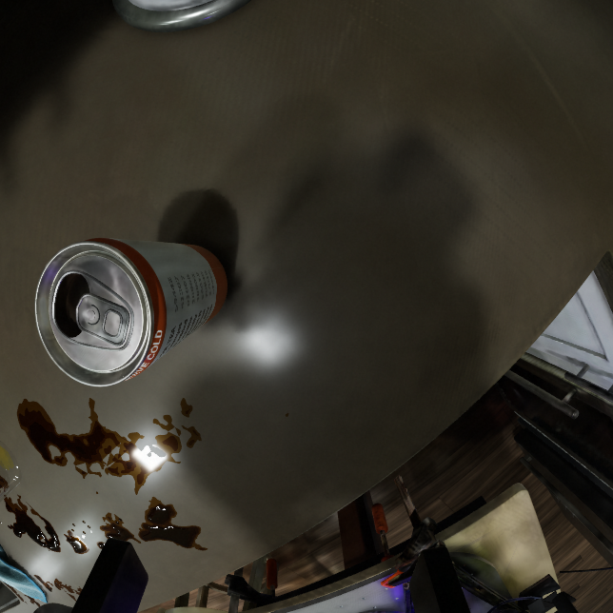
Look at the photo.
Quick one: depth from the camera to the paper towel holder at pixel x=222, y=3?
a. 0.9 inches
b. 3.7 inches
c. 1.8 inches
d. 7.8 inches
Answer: d
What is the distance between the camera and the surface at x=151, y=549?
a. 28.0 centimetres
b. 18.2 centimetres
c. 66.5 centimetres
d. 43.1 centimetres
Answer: a
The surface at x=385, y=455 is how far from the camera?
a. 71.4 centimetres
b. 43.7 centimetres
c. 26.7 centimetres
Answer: c
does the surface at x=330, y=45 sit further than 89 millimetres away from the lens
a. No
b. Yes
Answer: b
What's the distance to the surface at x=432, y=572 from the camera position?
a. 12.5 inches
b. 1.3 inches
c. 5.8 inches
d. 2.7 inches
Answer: d
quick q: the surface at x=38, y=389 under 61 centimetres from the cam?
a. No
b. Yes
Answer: b
